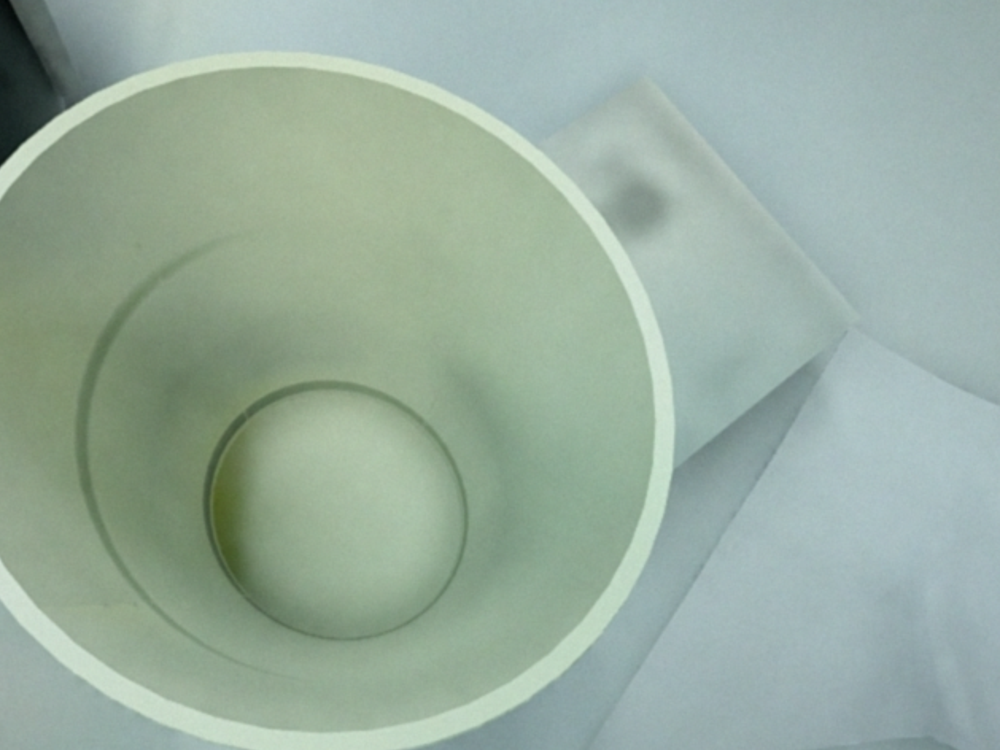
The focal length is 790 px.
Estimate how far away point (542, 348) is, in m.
0.10
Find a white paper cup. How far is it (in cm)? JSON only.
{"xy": [237, 483], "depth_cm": 14.8}
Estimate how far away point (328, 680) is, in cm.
9.2
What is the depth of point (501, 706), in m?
0.07
